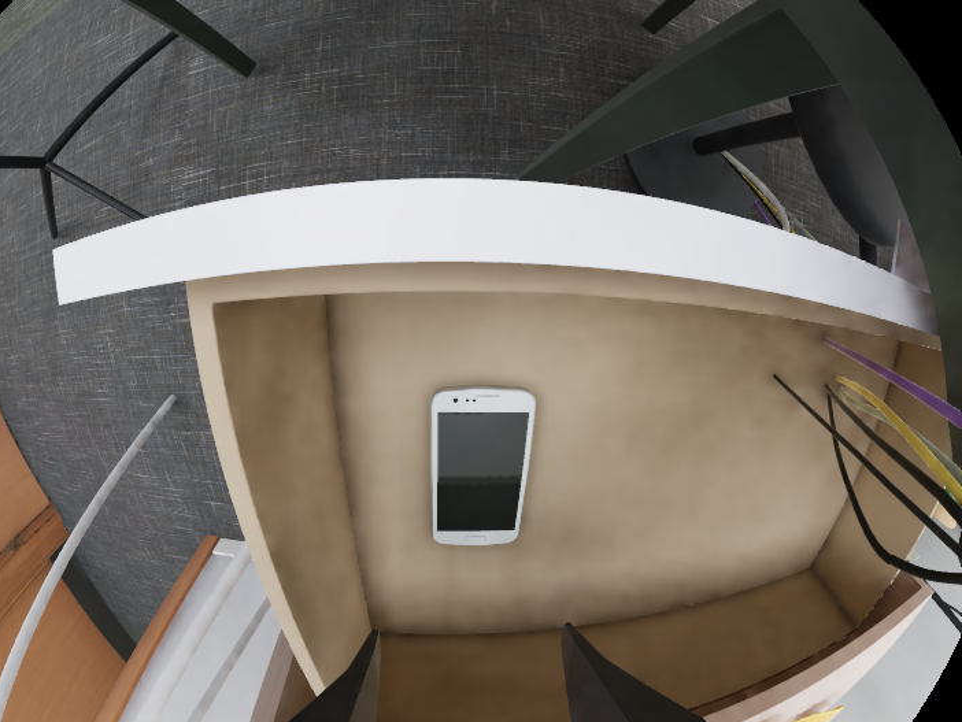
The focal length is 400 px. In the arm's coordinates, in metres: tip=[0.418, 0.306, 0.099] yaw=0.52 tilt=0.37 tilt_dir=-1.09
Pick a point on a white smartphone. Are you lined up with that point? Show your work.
White smartphone: pixel (473, 437)
Where the gripper would land: (461, 466)
Gap right in the image ≈ 0.007 m
Gap up in the image ≈ 0.021 m
Image right, in the arm's axes = (cos(yaw), sin(yaw)) = (cos(0.52), sin(0.52)) = (0.868, 0.497)
Image up, in the arm's axes = (-sin(yaw), cos(yaw)) = (-0.497, 0.868)
Move = gap right · image right + gap up · image up = 0.007 · (0.868, 0.497) + 0.021 · (-0.497, 0.868) = (-0.004, 0.022) m
Target = tip + move = (0.418, 0.306) + (-0.004, 0.022) = (0.414, 0.328) m
Distance to move = √((-0.004)² + 0.022²) = 0.022 m
Lined up (within 0.02 m)? 0.022 ≥ 0.02, so no
